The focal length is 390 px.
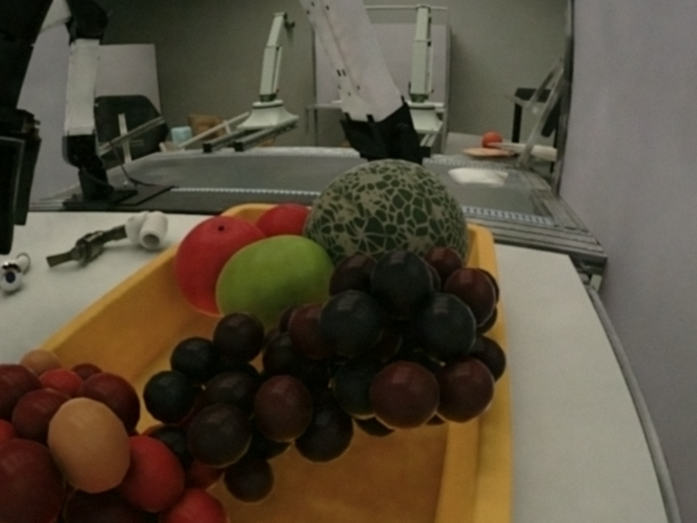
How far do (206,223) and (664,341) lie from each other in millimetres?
419

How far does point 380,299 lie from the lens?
5.02 inches

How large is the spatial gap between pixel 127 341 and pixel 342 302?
19.0 cm

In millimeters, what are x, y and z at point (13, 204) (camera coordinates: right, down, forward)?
(-221, -45, 190)

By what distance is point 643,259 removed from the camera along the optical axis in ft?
1.152

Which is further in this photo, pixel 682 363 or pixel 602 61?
pixel 602 61

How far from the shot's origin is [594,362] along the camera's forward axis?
0.846ft

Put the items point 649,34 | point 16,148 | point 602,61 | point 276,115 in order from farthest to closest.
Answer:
point 276,115
point 602,61
point 649,34
point 16,148

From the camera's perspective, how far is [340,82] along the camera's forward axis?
431 millimetres

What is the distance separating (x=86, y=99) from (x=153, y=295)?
1.996 ft

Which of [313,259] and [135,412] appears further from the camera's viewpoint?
[313,259]

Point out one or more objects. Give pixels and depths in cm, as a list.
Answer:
- dark purple grapes [382,329]: 12.4 cm
- white pipe fitting [149,226]: 42.9 cm
- red grapes [26,488]: 6.4 cm
- white water faucet [4,272]: 34.0 cm
- dark metal water faucet [88,247]: 41.8 cm

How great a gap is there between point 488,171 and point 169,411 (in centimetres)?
80.5

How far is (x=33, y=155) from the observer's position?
0.258 m

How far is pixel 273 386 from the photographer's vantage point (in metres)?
0.126

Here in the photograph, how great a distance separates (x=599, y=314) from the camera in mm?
341

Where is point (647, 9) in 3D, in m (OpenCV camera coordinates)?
(0.350, -0.306, 0.298)

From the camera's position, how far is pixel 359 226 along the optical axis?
0.752 feet
